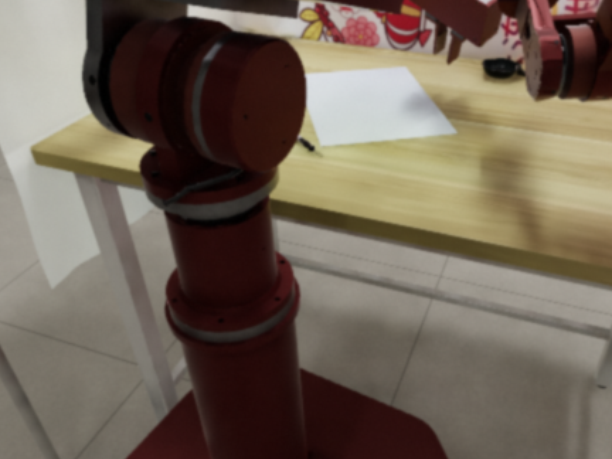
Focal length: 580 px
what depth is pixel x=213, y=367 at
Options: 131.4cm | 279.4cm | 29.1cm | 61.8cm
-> 61.8cm
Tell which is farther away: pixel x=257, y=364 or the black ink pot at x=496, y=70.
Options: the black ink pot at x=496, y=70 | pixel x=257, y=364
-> the black ink pot at x=496, y=70
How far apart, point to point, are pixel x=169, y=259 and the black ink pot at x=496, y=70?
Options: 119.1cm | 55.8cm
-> 119.1cm
